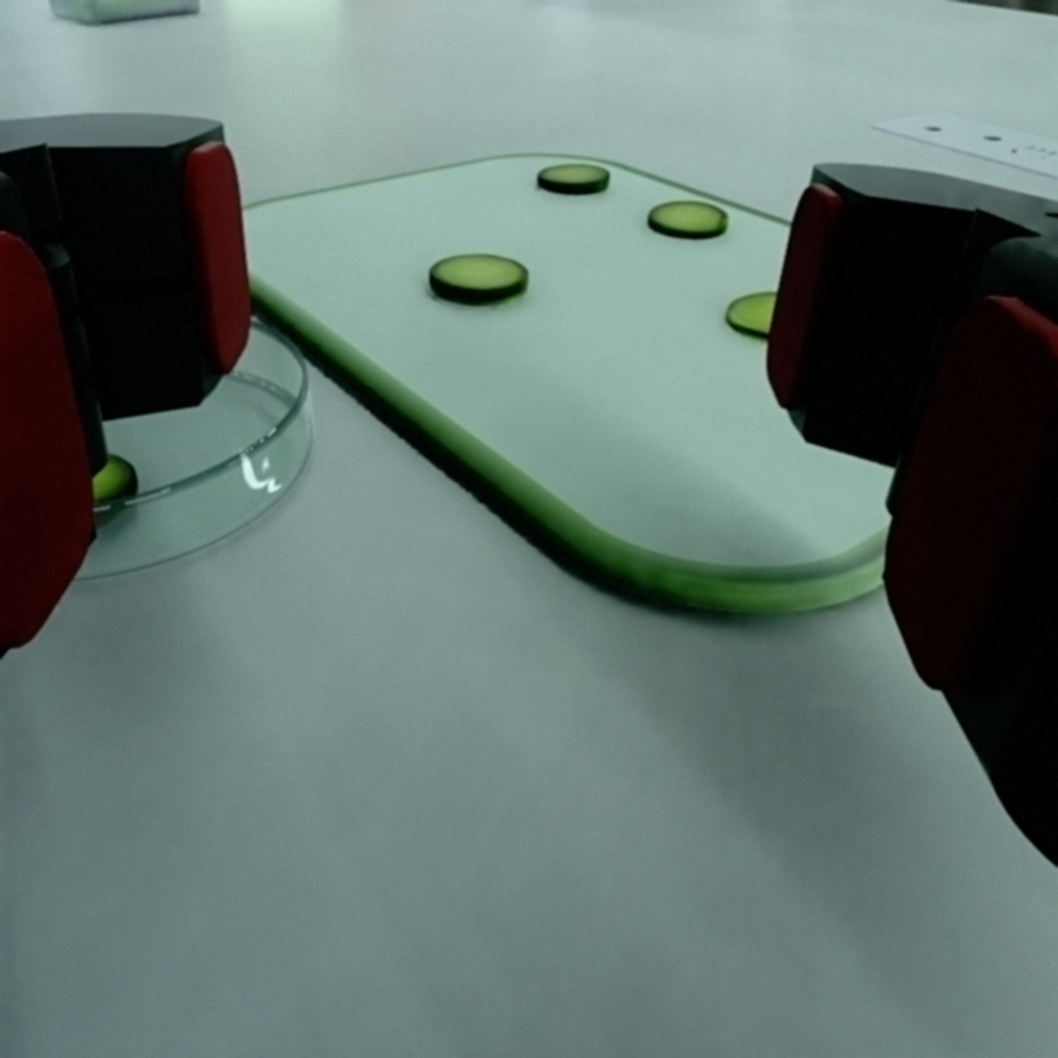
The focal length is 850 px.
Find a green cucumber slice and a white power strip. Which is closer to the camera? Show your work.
Green cucumber slice: pixel (477, 277), depth ~ 27.9 cm
White power strip: pixel (947, 128), depth ~ 50.3 cm
Depths: 27.9 < 50.3
Closer to the camera: green cucumber slice
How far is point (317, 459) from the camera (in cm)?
21.6
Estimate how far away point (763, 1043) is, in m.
0.111
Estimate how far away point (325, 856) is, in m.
0.130
